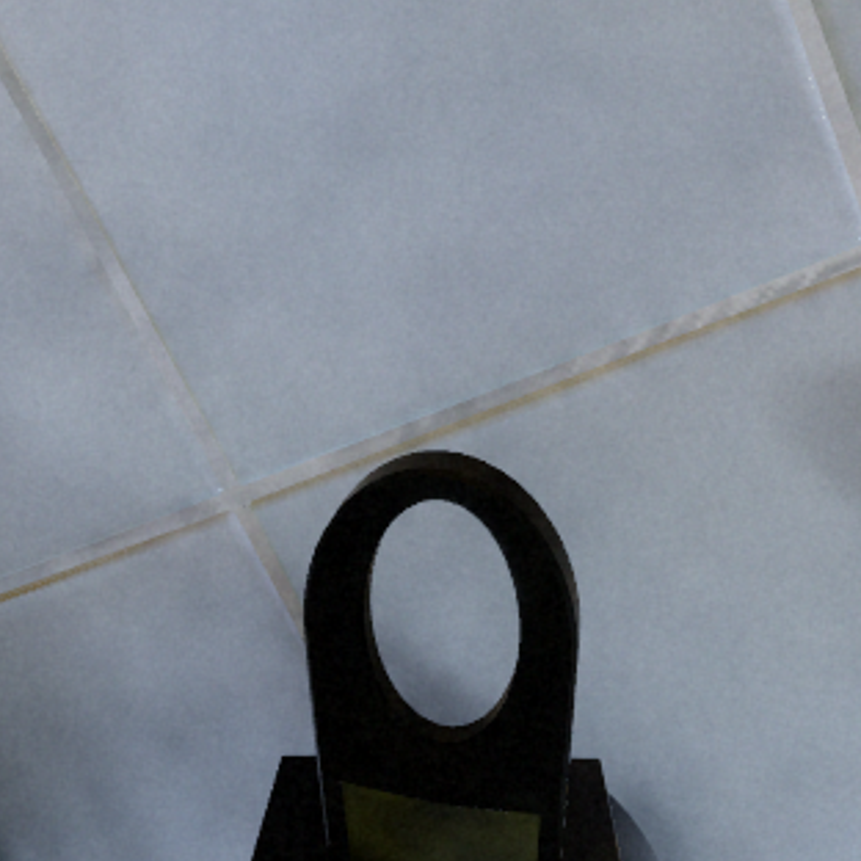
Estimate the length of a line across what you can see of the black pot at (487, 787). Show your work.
Physical size ≈ 2.3 cm
Edges: (311, 713), (574, 713)
Apparent size = 574 - 311 = 263 px
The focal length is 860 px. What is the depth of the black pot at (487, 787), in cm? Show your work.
Depth = focal length · physical size / apparent size = 860 · 2.3 / 263 = 7.5 cm
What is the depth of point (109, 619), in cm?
16.1
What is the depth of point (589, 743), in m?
0.151
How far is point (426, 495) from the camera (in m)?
0.069
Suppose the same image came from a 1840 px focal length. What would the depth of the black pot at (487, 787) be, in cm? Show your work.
Depth = focal length · physical size / apparent size = 1840 · 2.3 / 263 = 16.1 cm
